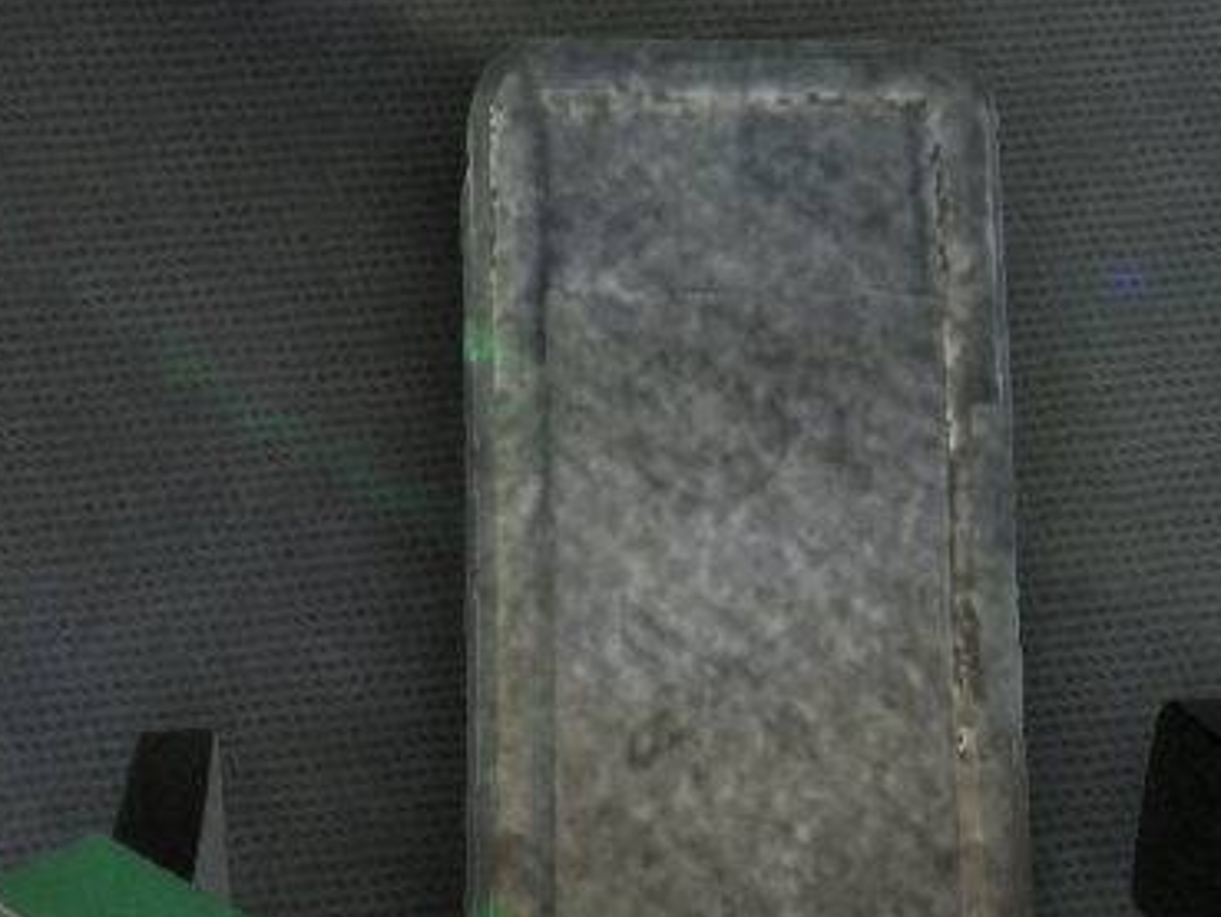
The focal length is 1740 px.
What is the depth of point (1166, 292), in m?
0.199
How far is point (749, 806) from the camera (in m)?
0.158
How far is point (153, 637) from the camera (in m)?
0.188
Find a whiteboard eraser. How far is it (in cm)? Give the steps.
Pixel: (676, 349)
Opposite edges: (467, 594), (1015, 592)
Size in the image = sqrt((1015 - 467)^2 + (594 - 592)^2) = 548 px
True size ≈ 5.1 cm
Depth = focal length * true size / size in the image = 1740 * 5.1 / 548 = 16.2 cm
